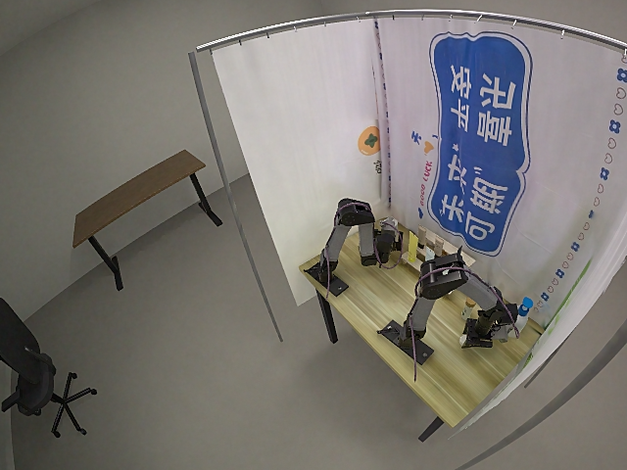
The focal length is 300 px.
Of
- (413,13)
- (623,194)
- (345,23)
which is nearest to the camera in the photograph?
(623,194)

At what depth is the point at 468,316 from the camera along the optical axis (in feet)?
3.283

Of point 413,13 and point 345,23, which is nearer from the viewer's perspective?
point 413,13

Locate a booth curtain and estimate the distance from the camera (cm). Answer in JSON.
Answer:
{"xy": [327, 83], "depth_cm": 100.4}

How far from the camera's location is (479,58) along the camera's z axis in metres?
0.644

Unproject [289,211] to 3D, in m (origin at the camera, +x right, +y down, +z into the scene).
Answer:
(-0.100, -0.096, 1.221)

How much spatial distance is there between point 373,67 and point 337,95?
0.676 ft

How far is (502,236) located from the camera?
973 mm

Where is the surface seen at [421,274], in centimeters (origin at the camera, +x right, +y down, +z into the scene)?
(29.4, 10.8, 76.2)

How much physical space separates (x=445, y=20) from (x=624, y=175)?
2.268 feet

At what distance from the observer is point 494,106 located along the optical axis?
696 mm

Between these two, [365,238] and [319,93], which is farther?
[365,238]

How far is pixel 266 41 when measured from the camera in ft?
2.666

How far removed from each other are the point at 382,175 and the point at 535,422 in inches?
48.00

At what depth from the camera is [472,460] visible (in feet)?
1.852

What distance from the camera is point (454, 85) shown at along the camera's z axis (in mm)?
812

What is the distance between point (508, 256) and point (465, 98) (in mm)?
596

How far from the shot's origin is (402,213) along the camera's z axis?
144.7cm
